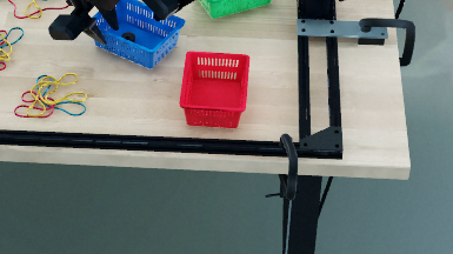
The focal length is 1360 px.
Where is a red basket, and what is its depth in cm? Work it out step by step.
Location: (214, 106)
Edge pixels: (181, 87), (246, 92)
Apparent size = sqrt((246 - 181)^2 + (92 - 87)^2) = 65 px
Real size ≈ 11.5 cm
Depth = focal length * real size / apparent size = 1360 * 11.5 / 65 = 240.6 cm
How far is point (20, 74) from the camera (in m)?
2.499
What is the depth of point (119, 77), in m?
2.499
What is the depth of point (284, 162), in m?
2.338
